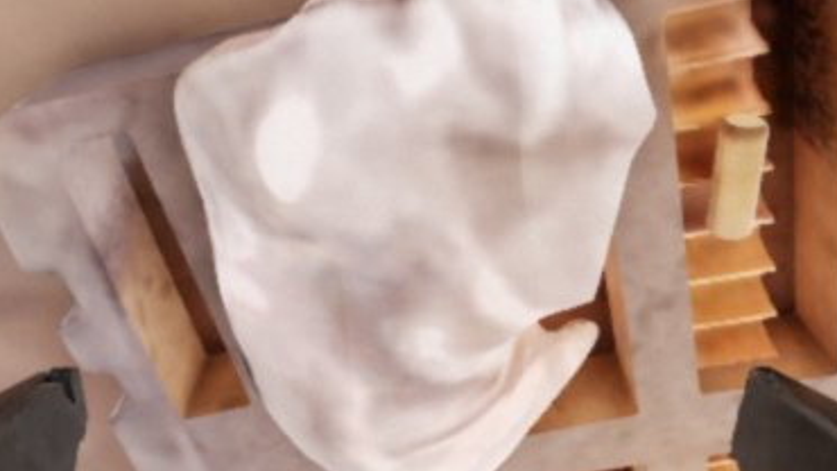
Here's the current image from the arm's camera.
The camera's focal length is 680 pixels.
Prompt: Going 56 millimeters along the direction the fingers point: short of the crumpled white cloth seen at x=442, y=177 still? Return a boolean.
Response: False

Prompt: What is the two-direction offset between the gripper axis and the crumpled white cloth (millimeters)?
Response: Right: 5 millimeters; up: 23 millimeters.

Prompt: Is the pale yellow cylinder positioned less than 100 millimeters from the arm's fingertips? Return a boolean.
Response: True

